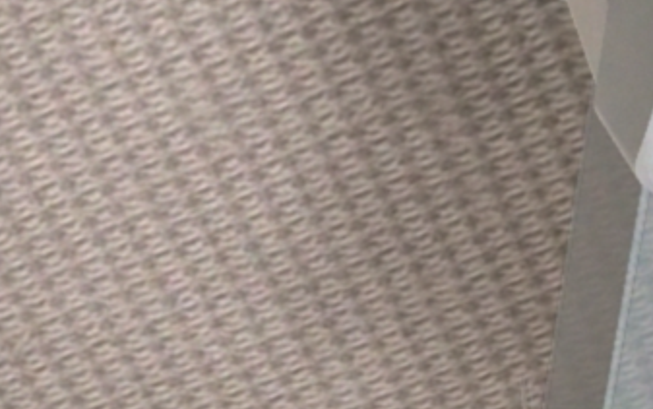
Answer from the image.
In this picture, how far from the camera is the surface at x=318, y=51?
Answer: 55.5 cm
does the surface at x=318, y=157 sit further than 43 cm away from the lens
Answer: Yes
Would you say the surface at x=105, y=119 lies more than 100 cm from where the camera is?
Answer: No
